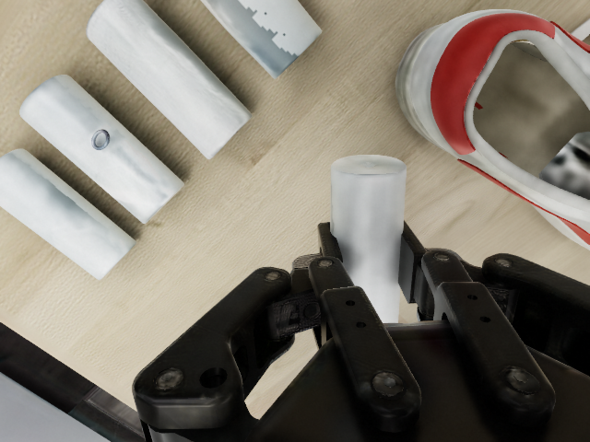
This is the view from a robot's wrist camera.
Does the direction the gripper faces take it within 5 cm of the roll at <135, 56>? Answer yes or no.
no
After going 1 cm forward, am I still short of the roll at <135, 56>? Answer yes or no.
yes
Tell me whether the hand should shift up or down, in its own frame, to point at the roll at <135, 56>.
up
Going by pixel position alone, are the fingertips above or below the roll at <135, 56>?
below
